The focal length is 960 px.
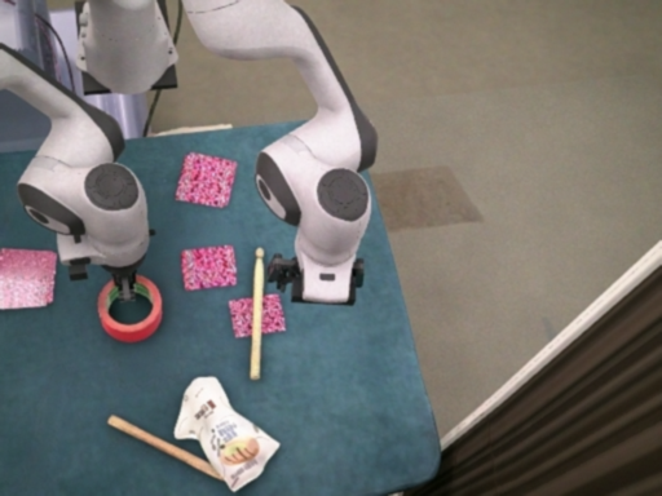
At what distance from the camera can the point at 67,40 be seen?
86.87 inches

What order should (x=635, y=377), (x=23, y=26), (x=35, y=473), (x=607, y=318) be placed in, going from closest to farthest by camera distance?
1. (x=635, y=377)
2. (x=607, y=318)
3. (x=35, y=473)
4. (x=23, y=26)

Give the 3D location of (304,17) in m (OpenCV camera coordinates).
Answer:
(-0.034, -0.294, 1.219)

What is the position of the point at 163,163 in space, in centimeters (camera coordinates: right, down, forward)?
(-30.0, -15.2, 171.3)

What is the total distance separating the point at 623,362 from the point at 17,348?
0.98 metres

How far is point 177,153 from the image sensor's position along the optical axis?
5.660 feet

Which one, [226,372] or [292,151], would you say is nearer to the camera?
[292,151]

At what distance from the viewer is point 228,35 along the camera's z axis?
1.15 m

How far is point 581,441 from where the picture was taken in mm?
1052

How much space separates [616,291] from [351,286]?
426 millimetres

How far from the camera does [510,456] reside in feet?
4.30

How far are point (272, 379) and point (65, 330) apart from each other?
34.7 cm

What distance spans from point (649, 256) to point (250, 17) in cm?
53.7

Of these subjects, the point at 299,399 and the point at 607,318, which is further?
the point at 299,399

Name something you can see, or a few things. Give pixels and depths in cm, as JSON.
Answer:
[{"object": "red tape roll", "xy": [142, 327], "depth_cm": 153.2}, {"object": "white crumpled snack bag", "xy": [243, 448], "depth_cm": 149.1}, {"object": "wooden drumstick", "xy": [198, 464], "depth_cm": 148.9}, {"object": "pink cards", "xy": [219, 270], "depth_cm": 164.1}, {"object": "pink card", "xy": [239, 322], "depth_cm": 160.5}]

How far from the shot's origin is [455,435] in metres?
1.67

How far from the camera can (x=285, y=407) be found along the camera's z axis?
156.1 cm

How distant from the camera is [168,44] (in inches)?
70.88
